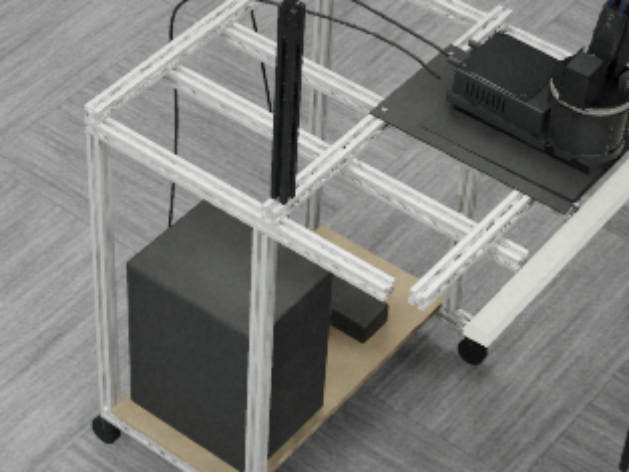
(1) Is the surface at (380, 131) more distant from the camera than 2.8 m? Reply YES or NO.
Solution: NO
(2) Depth to the surface at (33, 330), please.
Solution: about 2.64 m
(3) Give the depth of the surface at (21, 209) relative to the camera.
Solution: about 2.82 m
(4) Depth reading at the surface at (79, 444)?
Solution: about 2.49 m
(5) How far would I have to move to get from the surface at (390, 3) to the surface at (21, 209) in a straight line?
Solution: about 0.80 m
(6) How far is the surface at (390, 3) from where the picture was taken?
Solution: about 3.23 m
(7) Does the camera see the surface at (619, 91) from a shorter distance than the surface at (5, 422)? Reply YES or NO.
Solution: YES
(8) How far apart are the surface at (79, 444) and the surface at (380, 131) in real space, point to point?
Solution: about 0.69 m
